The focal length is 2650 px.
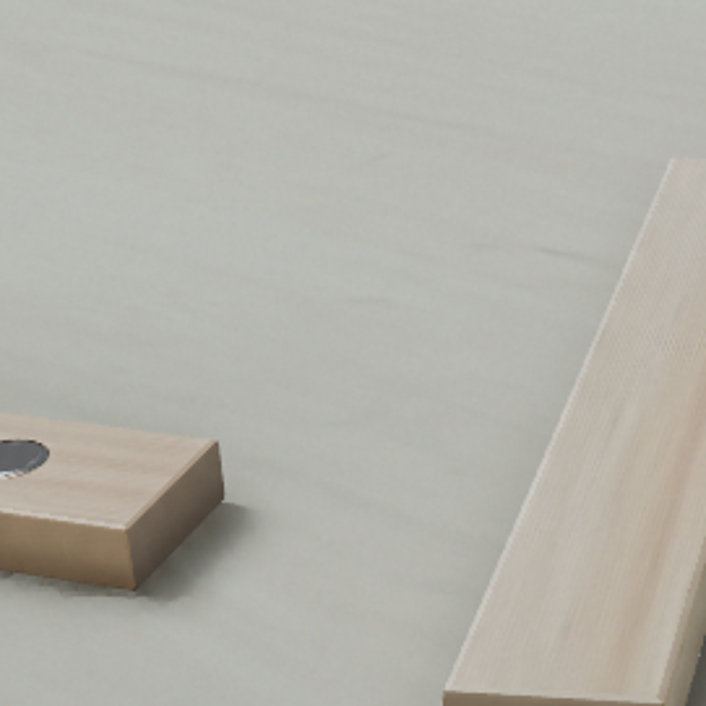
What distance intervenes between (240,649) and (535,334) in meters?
0.062

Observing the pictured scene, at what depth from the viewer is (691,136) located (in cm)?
31.2

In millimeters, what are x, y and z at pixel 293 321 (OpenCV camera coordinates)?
(-6, -3, 275)

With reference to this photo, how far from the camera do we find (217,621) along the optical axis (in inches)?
8.74

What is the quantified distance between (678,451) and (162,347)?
2.57 inches

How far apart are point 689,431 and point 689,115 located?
0.095m

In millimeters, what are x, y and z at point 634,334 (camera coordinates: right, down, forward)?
(27, -2, 250)

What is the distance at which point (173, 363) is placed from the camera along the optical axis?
268 mm

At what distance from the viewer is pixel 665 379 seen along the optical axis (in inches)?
9.47

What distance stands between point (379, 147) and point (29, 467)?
9.4cm

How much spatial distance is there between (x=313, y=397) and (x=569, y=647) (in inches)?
2.49

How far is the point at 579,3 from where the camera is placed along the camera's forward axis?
0.360m

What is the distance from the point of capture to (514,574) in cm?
21.2

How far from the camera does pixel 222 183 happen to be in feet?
1.021

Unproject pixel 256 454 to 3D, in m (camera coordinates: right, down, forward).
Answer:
(-0.009, 0.009, 0.248)

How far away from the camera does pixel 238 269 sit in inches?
11.34

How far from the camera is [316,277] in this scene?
0.932ft
